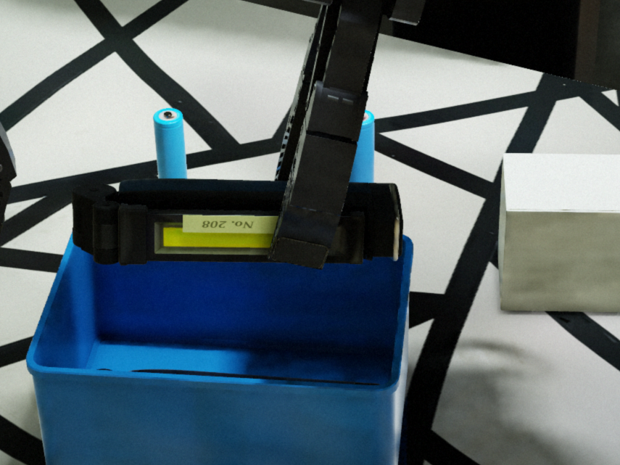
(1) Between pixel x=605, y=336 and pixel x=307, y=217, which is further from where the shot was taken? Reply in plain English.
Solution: Of the two, pixel x=307, y=217 and pixel x=605, y=336, the farther is pixel x=605, y=336.
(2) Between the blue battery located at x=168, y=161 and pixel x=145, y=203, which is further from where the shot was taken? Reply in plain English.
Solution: Of the two, pixel x=145, y=203 and the blue battery located at x=168, y=161, the farther is the blue battery located at x=168, y=161.
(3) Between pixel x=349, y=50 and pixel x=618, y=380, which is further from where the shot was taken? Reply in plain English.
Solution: Of the two, pixel x=618, y=380 and pixel x=349, y=50, the farther is pixel x=618, y=380.
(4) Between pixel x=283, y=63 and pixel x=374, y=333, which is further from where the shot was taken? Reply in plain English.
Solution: Of the two, pixel x=374, y=333 and pixel x=283, y=63, the farther is pixel x=283, y=63.
